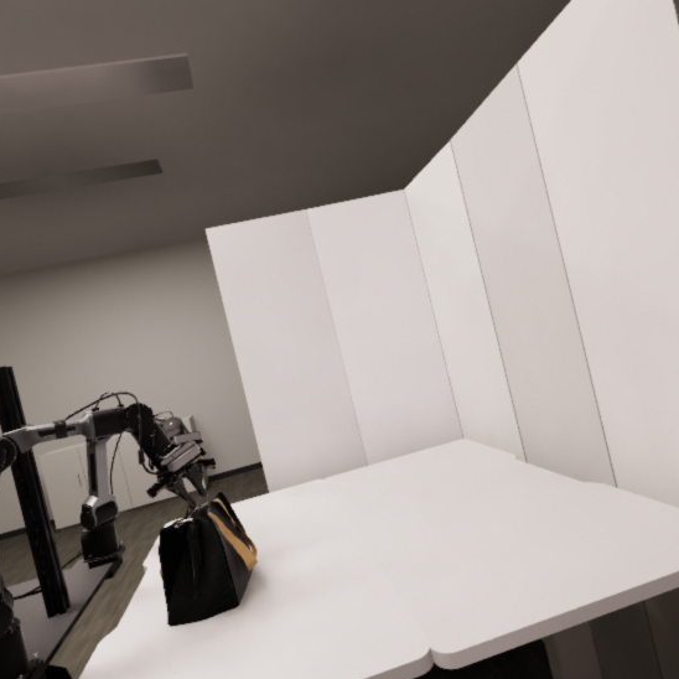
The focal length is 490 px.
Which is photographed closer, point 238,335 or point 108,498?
point 108,498

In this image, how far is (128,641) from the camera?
95.9 centimetres

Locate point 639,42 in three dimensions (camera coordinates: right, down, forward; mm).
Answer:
(531, -525, 887)

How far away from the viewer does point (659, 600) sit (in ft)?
3.734

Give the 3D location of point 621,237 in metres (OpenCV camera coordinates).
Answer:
(0.580, -0.210, 1.019)

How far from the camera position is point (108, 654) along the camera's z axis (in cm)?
92.3

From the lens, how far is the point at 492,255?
1.517m

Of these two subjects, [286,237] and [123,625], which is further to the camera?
[286,237]

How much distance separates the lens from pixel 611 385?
114.0cm

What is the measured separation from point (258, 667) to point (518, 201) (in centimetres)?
122.6

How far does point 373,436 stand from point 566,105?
1.308 meters

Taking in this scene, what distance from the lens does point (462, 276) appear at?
172.8 centimetres

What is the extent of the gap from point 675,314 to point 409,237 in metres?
1.204

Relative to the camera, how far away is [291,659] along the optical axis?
77.6 centimetres

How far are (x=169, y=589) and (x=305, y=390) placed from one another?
3.336ft

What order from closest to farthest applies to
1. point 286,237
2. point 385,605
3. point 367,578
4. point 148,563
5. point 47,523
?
point 385,605 → point 367,578 → point 47,523 → point 148,563 → point 286,237

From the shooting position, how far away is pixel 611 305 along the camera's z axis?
1086mm
